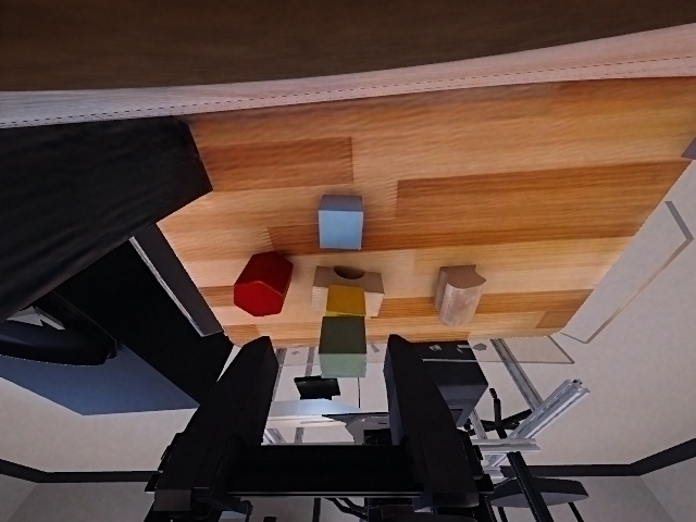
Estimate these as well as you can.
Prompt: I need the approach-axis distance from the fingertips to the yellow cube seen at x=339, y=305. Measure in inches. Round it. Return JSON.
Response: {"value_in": 2}

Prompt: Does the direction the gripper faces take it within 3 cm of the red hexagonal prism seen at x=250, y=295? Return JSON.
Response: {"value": false}

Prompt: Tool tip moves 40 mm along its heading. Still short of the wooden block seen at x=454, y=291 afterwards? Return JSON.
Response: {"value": true}

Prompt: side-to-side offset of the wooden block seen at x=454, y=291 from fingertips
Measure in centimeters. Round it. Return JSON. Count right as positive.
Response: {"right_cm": 10}

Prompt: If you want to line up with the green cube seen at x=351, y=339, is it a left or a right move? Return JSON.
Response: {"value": "right"}

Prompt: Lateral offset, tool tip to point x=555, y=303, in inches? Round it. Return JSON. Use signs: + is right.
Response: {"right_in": 9}

